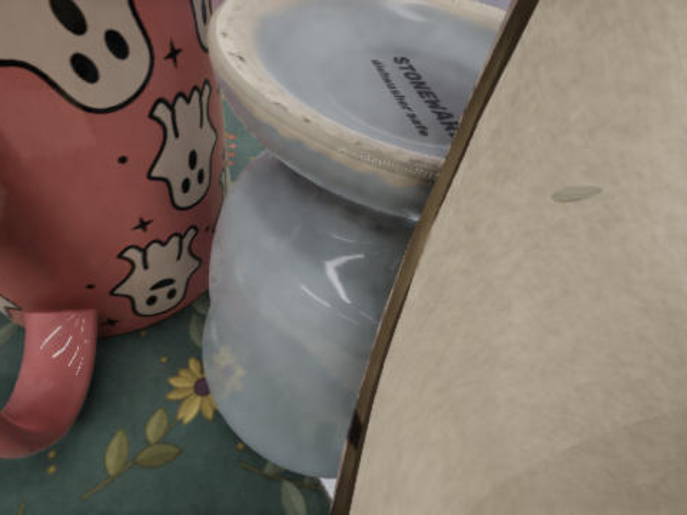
depth at the point at (422, 65) = 7.1 centimetres.
the point at (276, 447) distance from lens = 9.6 centimetres.
the point at (33, 451) distance to camera = 7.0 centimetres.
distance camera to the point at (65, 162) = 6.6 centimetres.
the point at (10, 140) z distance from camera = 5.8 centimetres.
the point at (324, 2) depth (from camera) = 6.8 centimetres.
the point at (173, 455) camera depth = 9.8 centimetres.
